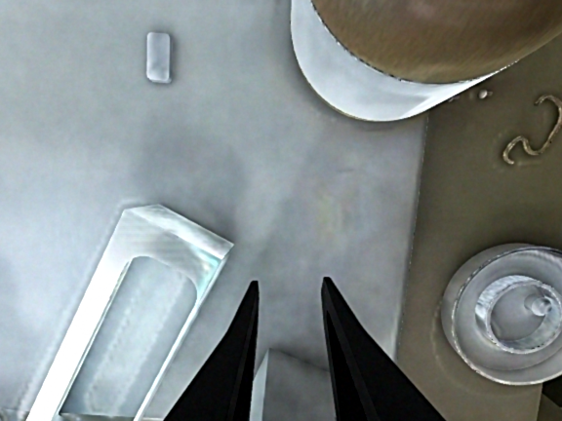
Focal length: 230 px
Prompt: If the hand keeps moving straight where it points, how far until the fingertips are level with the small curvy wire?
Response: Along where the gripper points, the separation between its tips and the small curvy wire is 11.7 centimeters.

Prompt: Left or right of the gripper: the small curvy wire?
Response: To reach the small curvy wire, the hand has to go right.

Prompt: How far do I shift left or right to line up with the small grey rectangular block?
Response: In the left-right direction, the small grey rectangular block is displaced from the claw by 11.0 centimeters left.

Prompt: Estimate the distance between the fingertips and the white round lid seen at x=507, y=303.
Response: The white round lid lies roughly 23.9 centimeters from the fingertips.

